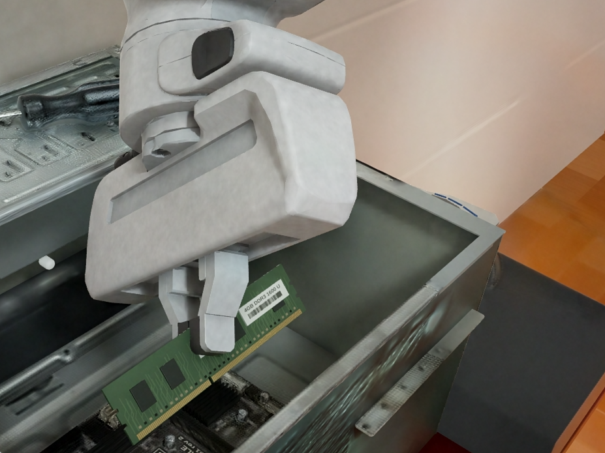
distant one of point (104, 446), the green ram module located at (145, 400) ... Point (104, 446).
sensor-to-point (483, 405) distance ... 64.1 centimetres.
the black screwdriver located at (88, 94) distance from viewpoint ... 61.3 centimetres.
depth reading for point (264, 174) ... 40.5 centimetres.
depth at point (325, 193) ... 39.5 centimetres.
